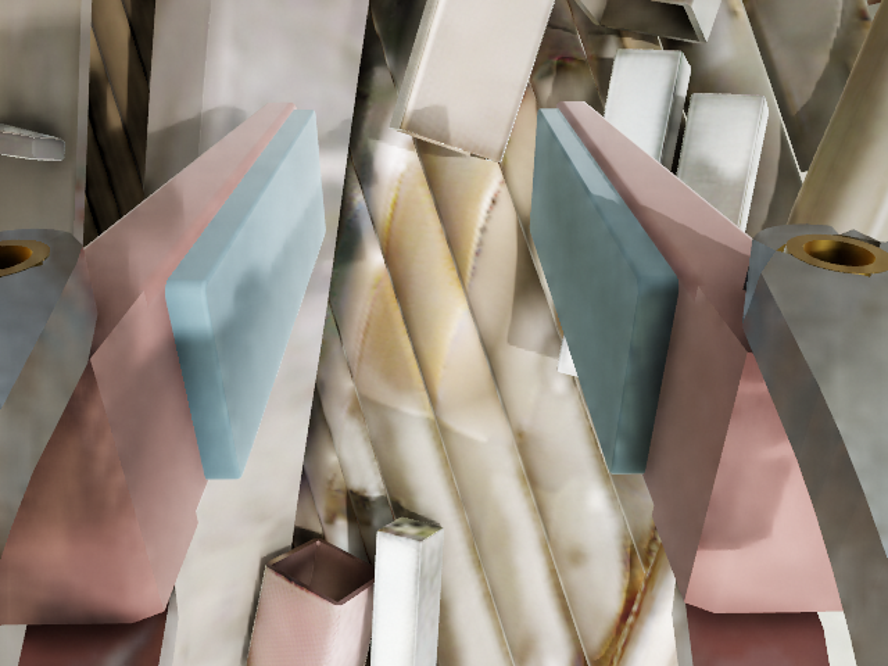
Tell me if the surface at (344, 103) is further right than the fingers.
No.
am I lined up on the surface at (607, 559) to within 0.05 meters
No.
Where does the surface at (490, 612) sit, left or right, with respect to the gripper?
Right.
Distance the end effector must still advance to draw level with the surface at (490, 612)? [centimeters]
About 2.2 centimeters.
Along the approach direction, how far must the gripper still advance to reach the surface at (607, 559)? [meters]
About 0.015 meters.
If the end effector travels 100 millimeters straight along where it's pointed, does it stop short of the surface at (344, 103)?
No.
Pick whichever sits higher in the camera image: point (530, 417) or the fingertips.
The fingertips.
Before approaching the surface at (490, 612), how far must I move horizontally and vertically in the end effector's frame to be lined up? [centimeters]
Right by 1.6 centimeters, then down by 12.8 centimeters.
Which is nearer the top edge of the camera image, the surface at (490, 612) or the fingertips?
The fingertips.
